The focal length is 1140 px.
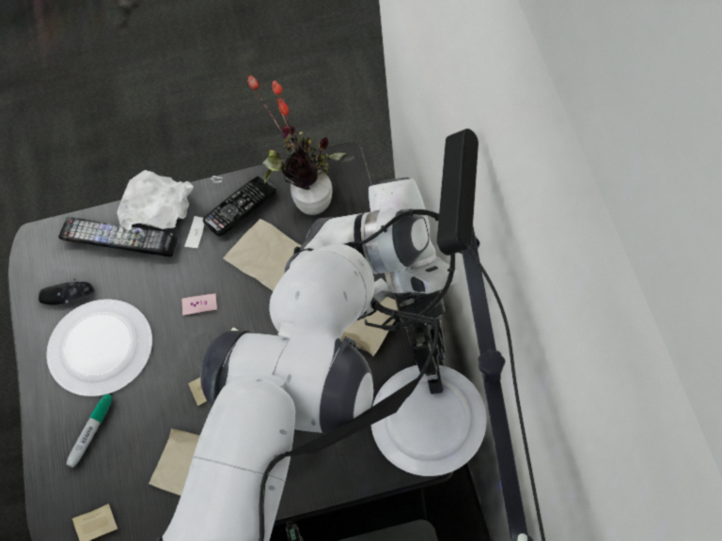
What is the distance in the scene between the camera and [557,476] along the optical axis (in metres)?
1.55

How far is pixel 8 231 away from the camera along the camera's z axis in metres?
3.18

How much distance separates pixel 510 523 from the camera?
1333 millimetres

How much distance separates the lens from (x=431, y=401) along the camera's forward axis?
6.124ft

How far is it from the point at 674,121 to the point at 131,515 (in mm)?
1309

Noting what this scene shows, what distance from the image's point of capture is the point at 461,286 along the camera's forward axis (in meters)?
2.03

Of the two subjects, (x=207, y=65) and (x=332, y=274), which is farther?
(x=207, y=65)

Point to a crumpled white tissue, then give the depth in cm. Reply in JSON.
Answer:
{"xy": [152, 193], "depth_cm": 210.1}

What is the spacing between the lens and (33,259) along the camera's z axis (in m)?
2.10

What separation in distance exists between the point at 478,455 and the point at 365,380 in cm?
107.7

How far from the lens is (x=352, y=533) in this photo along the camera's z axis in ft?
6.79

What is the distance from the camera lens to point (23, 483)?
2.81m

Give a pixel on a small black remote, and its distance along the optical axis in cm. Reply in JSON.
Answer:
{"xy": [69, 289], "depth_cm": 203.9}

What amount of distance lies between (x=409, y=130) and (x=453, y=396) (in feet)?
1.91

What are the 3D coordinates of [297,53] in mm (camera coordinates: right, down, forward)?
(-190, -651, 3418)

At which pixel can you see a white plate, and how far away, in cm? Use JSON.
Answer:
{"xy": [92, 341], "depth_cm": 199.2}

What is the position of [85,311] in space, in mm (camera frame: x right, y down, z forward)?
(-492, 73, 2033)

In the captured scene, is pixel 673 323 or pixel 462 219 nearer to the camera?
pixel 673 323

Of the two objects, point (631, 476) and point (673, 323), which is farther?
point (631, 476)

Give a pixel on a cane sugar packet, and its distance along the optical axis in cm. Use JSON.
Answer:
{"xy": [99, 517], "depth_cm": 183.4}

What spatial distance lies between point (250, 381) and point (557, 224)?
0.39 meters

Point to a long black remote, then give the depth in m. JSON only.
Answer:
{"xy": [138, 236], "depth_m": 2.081}
